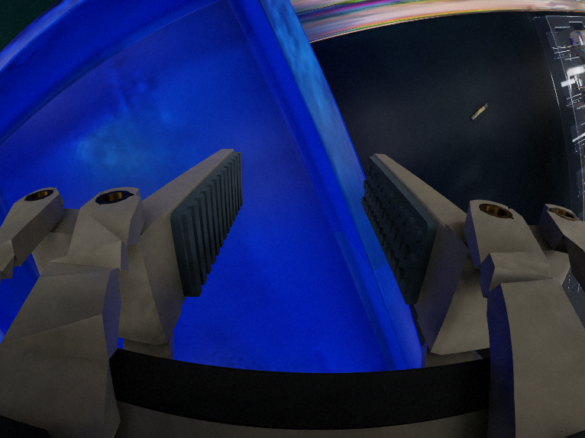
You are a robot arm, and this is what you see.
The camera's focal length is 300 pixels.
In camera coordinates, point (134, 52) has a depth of 179 mm.
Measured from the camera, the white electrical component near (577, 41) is 201 mm away.
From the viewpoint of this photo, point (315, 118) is 138 mm away.
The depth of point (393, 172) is 78 mm.
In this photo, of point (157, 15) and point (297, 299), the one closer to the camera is point (157, 15).
